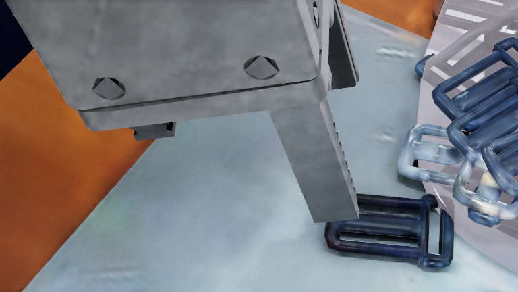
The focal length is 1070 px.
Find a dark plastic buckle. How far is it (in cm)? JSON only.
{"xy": [376, 219], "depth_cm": 36.7}
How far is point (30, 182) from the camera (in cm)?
39.5
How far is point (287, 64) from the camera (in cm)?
16.6
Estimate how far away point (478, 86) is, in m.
0.386
